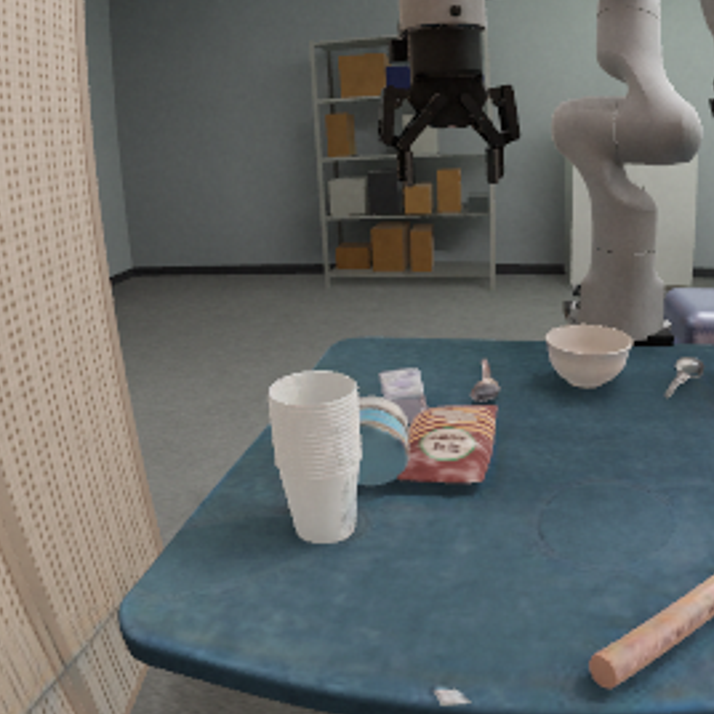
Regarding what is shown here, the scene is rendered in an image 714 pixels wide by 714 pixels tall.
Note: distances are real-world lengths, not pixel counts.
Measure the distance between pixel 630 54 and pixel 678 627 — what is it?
0.81 meters

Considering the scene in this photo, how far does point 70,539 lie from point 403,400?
623 mm

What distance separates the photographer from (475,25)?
0.53m

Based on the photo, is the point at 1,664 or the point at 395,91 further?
the point at 1,664

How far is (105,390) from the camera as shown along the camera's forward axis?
3.609 ft

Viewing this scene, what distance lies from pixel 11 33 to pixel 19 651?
892mm

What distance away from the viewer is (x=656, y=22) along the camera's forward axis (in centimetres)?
80.3

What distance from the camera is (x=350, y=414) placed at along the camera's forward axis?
1.612ft

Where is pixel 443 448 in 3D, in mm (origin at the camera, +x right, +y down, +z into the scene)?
(88, 93, 616)

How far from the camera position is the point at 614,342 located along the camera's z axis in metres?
0.83

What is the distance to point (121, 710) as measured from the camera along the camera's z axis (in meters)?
1.02

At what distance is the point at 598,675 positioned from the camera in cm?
35.1

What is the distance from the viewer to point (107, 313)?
1113 mm

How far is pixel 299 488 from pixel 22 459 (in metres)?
0.53

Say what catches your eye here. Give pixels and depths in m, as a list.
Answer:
- brown wooden rolling pin (646, 646): 0.349 m

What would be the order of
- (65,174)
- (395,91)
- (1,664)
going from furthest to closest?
(65,174), (1,664), (395,91)

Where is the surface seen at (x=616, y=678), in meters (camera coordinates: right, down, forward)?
(0.167, 0.208, 0.336)

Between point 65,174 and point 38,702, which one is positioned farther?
point 65,174
